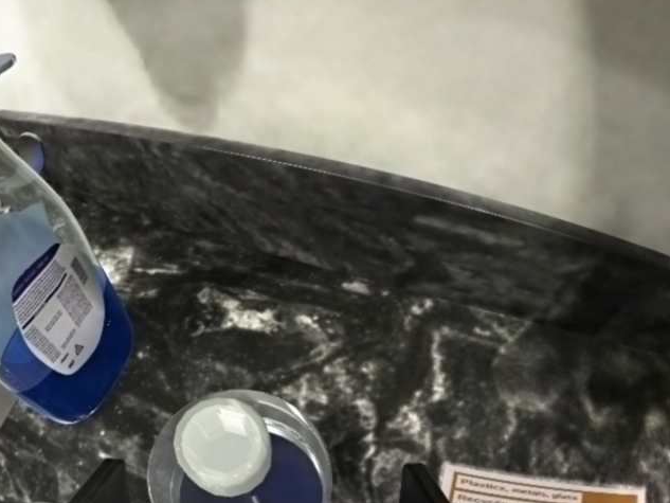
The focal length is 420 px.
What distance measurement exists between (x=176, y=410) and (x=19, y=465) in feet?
0.424

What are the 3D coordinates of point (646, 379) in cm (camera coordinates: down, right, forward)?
(11.6, 29.0, 30.2)

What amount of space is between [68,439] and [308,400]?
0.175m

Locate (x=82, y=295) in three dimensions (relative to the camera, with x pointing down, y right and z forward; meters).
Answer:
(0.027, -0.147, 0.212)

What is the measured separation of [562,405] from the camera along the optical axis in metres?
0.286

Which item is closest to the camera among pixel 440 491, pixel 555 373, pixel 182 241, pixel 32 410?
pixel 440 491

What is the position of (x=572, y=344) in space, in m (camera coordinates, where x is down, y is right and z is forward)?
(0.081, 0.210, 0.323)

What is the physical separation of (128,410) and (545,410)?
0.309 m

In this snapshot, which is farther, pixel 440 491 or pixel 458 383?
pixel 458 383

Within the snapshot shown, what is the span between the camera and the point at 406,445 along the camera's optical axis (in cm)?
26.1

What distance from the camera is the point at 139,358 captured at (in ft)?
0.923

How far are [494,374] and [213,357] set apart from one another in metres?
0.214

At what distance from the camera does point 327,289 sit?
34.2 cm

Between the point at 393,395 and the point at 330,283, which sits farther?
the point at 330,283

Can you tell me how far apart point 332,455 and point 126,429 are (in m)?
0.142

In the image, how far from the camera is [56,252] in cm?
18.4

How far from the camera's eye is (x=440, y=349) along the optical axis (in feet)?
1.027

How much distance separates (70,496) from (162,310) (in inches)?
6.38

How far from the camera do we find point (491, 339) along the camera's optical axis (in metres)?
0.322

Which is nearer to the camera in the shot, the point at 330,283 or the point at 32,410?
the point at 32,410

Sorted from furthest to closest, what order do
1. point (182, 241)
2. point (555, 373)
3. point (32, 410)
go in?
1. point (182, 241)
2. point (555, 373)
3. point (32, 410)

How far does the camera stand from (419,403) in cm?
28.2

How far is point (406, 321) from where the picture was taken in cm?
32.8
